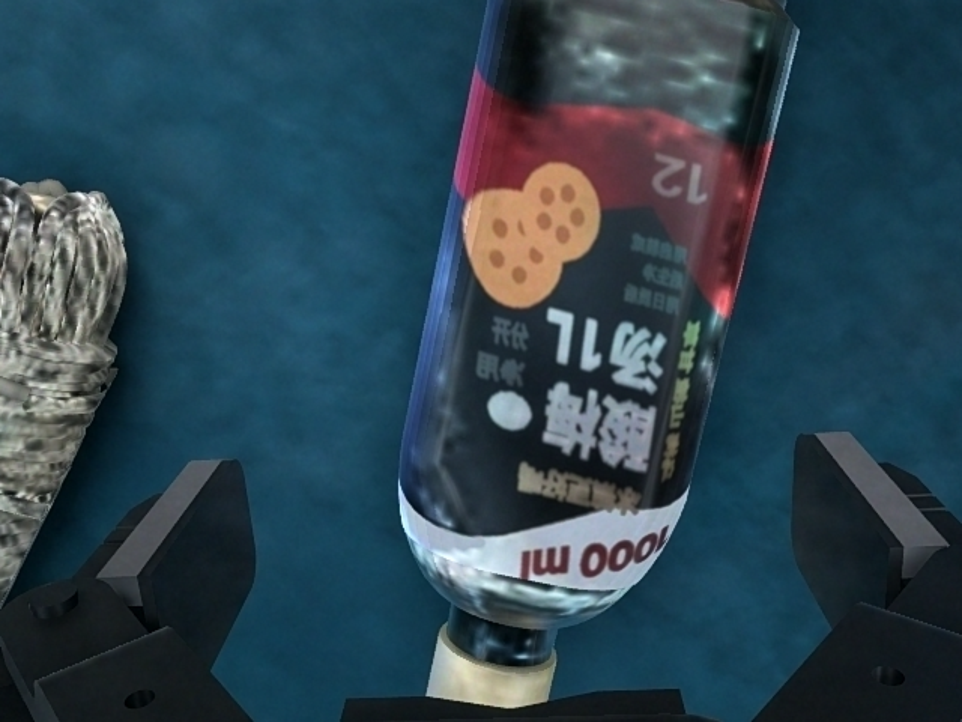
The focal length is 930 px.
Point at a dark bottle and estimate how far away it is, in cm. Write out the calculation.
Position in the image: (645, 196)
Edges: (431, 291), (722, 348)
Size in the image = sqrt((722 - 431)^2 + (348 - 291)^2) = 297 px
Physical size ≈ 6.3 cm
Depth = focal length * physical size / size in the image = 930 * 6.3 / 297 = 19.7 cm
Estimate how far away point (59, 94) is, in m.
0.252
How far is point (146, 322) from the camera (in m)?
0.260
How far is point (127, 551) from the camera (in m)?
0.116
